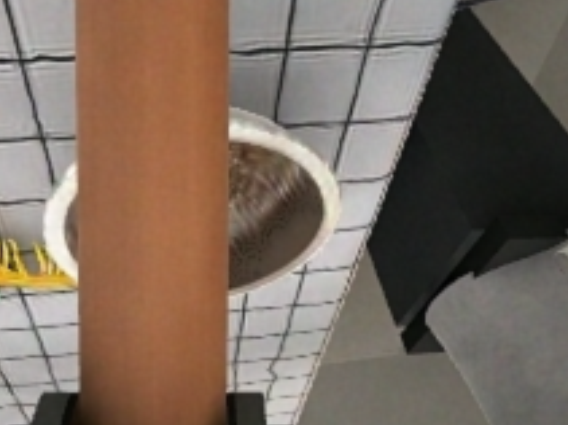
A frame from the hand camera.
The bowl at 273,224 and the surface at 135,324: distance? Use cm. A rough figure will do. Answer in JSON.
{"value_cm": 21}

Out of the bowl at 273,224 and the wooden stick at 127,380, which one is the farther away? Answer in JSON.
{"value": "bowl"}

What depth would a depth sensor at the camera report for the surface at 135,324? Use cm. A rough figure will do. Answer in JSON.
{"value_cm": 9}

Estimate depth: the surface at 308,240. Use cm. A rough figure will do. Answer in JSON.
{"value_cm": 28}

Find the distance between the wooden stick at 127,380 and the surface at 235,135. Use cm. A rough figure will do. Answer in JSON.
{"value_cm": 13}

